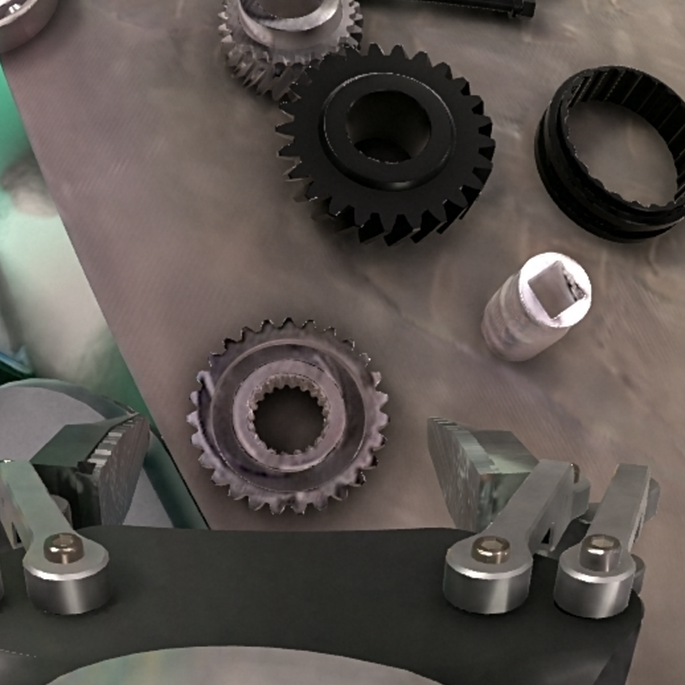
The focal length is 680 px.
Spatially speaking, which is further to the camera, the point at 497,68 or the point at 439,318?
the point at 497,68

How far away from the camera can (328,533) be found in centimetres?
9.9

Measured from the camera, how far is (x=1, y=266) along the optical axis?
0.957 meters

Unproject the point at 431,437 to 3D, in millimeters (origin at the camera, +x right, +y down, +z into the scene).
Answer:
(24, 26, 181)

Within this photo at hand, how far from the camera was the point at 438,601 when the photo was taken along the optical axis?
0.264ft

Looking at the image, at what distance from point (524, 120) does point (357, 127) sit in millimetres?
67

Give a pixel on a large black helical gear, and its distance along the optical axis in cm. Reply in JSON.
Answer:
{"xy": [421, 107], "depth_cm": 20.3}

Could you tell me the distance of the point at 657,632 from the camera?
0.197 meters

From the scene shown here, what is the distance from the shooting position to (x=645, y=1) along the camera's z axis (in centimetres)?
26.0

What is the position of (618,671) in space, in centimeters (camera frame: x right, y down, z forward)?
(3.3, 4.0, 7.1)

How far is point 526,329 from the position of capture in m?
0.188

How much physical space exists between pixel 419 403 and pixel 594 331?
66mm

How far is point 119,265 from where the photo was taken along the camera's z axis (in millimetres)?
215

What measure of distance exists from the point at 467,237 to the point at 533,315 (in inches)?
2.18

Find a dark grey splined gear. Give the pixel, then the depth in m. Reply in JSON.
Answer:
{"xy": [355, 418], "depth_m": 0.198}

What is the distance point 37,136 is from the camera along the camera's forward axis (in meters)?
0.225

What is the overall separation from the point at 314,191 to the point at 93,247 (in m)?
0.080

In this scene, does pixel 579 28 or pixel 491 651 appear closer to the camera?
pixel 491 651

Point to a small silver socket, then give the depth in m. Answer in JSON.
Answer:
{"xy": [544, 282], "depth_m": 0.202}

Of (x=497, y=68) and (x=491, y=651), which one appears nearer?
(x=491, y=651)
